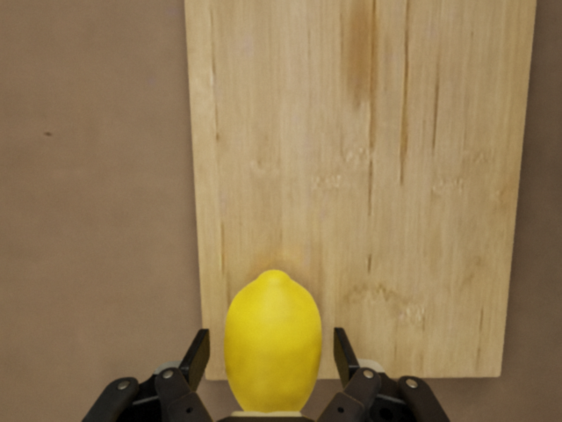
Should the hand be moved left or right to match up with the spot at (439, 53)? right
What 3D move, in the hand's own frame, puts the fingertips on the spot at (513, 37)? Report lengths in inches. 6.5 inches to the right, then 8.1 inches up, then 0.5 inches forward
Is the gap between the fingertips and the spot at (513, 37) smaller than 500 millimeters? yes
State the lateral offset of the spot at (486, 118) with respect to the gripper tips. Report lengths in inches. 6.0 inches to the right
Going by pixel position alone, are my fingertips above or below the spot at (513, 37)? below
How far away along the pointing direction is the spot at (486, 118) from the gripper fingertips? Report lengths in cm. around 1.3 centimeters
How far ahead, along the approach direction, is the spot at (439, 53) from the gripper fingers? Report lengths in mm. around 13 millimeters
